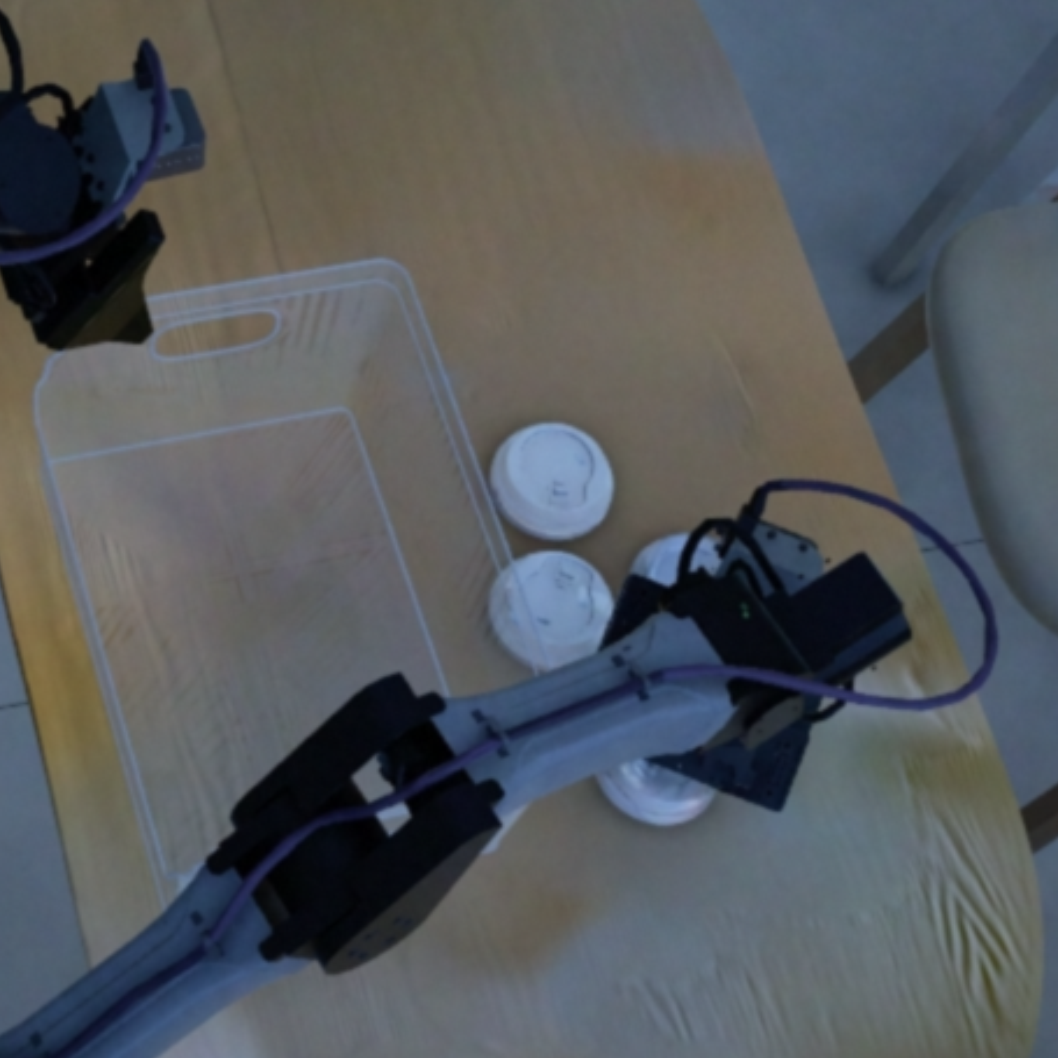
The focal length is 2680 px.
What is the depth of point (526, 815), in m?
1.645
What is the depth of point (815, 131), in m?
2.713
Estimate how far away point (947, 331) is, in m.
2.110
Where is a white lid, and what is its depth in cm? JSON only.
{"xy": [545, 466], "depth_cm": 174.4}
